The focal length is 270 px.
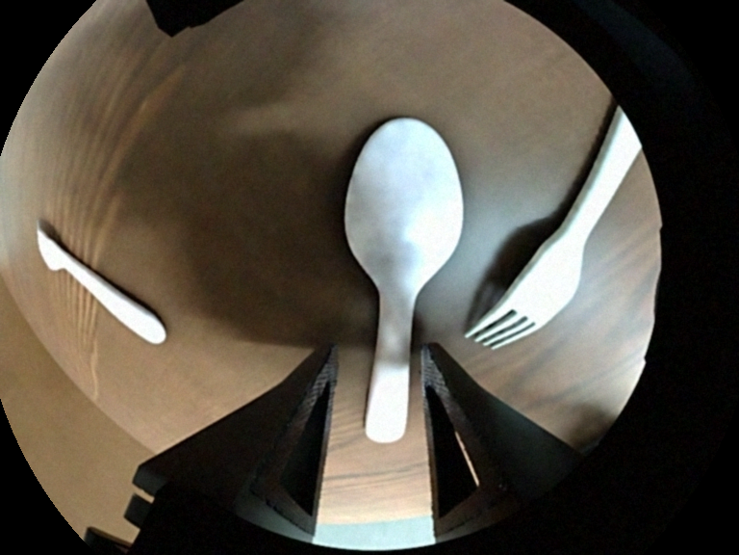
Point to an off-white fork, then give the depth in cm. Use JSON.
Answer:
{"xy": [534, 295], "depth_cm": 7.7}

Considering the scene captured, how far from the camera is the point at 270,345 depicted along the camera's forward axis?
11.1 centimetres

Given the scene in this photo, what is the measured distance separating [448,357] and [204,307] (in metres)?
0.103

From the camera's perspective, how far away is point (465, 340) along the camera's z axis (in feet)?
0.340

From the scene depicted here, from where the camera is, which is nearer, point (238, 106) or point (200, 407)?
point (238, 106)

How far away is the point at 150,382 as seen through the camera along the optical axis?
147 millimetres

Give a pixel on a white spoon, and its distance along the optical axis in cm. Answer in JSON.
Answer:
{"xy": [415, 232], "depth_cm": 6.9}

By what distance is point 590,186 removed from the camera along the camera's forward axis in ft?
0.211

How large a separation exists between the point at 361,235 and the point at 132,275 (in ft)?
0.401

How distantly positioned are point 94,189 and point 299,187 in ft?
0.378

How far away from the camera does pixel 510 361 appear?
0.358 feet

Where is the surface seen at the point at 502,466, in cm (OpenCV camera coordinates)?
(2.3, 3.2, 3.4)

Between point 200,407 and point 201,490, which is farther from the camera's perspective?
point 200,407

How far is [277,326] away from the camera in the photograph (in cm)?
10.5

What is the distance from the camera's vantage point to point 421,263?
76 mm

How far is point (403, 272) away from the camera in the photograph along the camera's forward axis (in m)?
0.079

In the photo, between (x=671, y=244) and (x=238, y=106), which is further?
(x=238, y=106)

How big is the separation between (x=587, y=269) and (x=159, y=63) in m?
0.186

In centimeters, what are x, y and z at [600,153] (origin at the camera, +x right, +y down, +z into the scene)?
(7.9, -4.2, 6.0)
